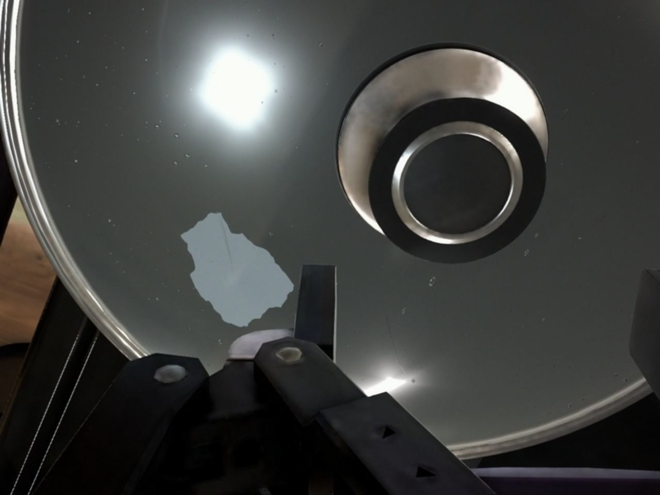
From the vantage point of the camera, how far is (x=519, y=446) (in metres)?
0.287

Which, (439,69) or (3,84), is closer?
(439,69)

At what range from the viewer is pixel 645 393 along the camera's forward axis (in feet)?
0.906

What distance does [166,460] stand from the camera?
119 millimetres

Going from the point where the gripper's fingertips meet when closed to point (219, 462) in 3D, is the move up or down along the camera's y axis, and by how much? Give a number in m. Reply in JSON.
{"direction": "down", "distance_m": 0.024}

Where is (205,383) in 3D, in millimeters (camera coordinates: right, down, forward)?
(-19, 21, 115)

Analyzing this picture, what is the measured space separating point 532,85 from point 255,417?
0.440 feet

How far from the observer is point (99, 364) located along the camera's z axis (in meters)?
0.368

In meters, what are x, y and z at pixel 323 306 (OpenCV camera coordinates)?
(-0.001, 0.011, 0.143)

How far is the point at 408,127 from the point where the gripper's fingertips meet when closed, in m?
0.045

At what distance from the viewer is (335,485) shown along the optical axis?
0.098 m

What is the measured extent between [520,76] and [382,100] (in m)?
0.038

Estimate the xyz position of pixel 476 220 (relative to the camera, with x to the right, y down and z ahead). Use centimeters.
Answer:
(3.9, -0.7, 19.7)

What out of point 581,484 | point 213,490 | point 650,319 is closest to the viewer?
point 581,484

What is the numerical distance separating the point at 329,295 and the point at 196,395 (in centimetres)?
4.2

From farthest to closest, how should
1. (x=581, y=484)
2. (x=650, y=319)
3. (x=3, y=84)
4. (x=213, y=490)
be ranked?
(x=3, y=84) → (x=650, y=319) → (x=213, y=490) → (x=581, y=484)

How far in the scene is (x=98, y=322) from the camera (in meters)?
0.259

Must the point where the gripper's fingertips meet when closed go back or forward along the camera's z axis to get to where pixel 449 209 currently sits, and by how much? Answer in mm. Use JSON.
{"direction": "forward", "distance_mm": 22}

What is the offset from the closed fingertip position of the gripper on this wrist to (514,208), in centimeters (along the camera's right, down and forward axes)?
(1.4, -2.1, 2.3)

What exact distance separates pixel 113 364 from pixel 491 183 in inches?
9.52

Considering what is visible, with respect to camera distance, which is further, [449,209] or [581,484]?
[449,209]

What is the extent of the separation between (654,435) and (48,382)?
308mm

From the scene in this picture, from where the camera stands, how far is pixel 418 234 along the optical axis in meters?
0.198

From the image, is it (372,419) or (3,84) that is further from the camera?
(3,84)

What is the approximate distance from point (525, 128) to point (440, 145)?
0.070 ft

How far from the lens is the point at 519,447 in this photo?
0.941ft

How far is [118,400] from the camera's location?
0.108 m
